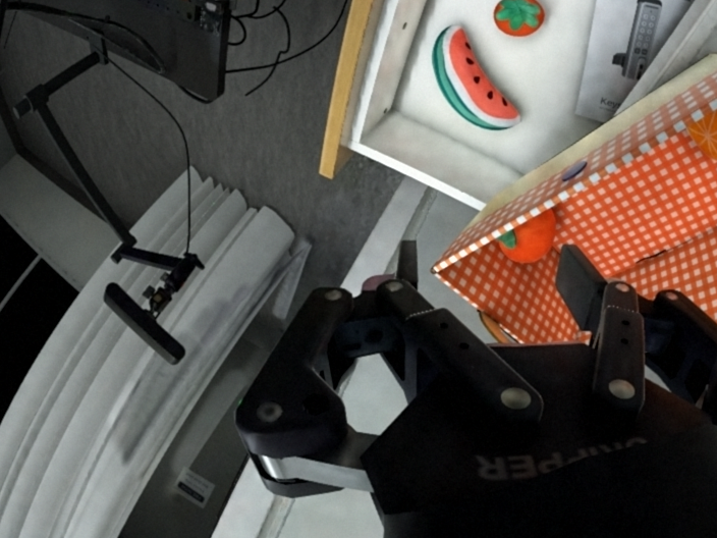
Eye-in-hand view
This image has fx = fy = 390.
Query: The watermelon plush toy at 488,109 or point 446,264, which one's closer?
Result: It's point 446,264.
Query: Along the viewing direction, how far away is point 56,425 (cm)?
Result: Its depth is about 126.7 cm.
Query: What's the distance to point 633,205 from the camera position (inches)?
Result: Somewhere near 10.0 in.
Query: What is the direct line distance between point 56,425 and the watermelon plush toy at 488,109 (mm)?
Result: Close to 1932 mm.
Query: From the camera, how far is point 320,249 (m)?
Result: I'd estimate 2.139 m.
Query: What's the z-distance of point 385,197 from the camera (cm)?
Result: Approximately 162.7 cm.
